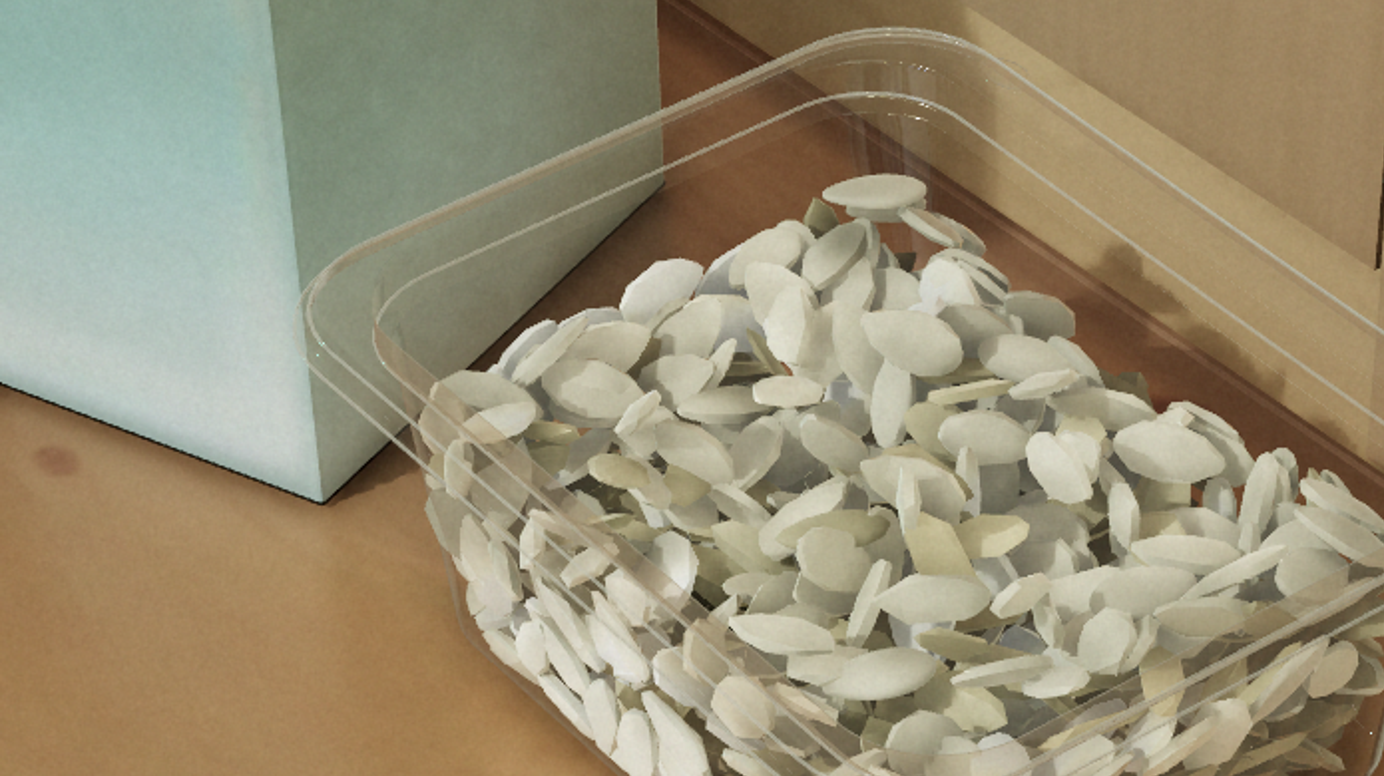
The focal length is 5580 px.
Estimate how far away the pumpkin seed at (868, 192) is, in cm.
97.5
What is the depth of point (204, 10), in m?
0.94
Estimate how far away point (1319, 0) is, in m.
0.94
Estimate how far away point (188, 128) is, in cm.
95.6
